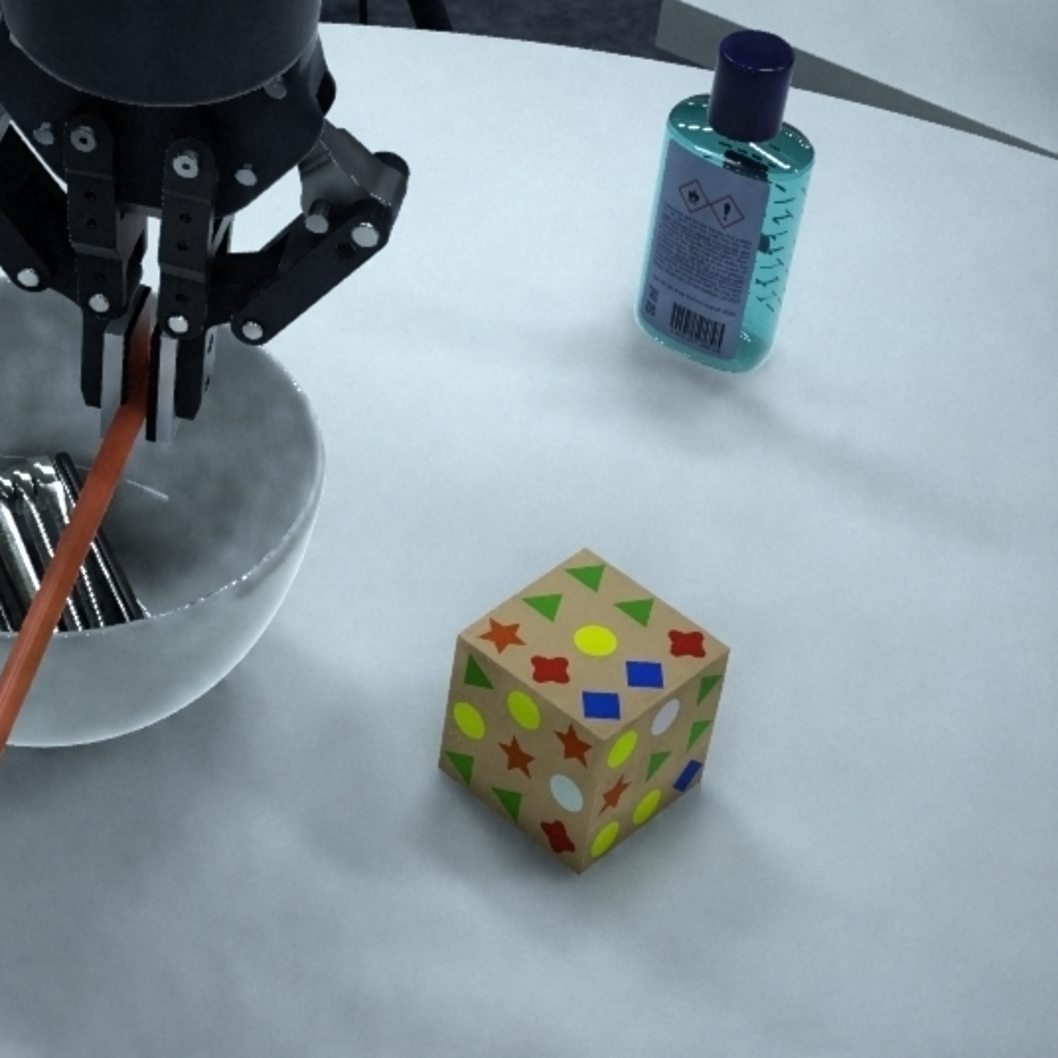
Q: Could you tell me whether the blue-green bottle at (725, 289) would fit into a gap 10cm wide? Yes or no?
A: yes
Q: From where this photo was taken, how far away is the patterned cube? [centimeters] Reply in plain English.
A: 78.3cm.
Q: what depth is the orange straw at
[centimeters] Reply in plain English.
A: Approximately 70.1cm.
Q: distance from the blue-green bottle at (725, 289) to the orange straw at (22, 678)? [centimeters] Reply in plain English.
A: Looks like 34.4cm.
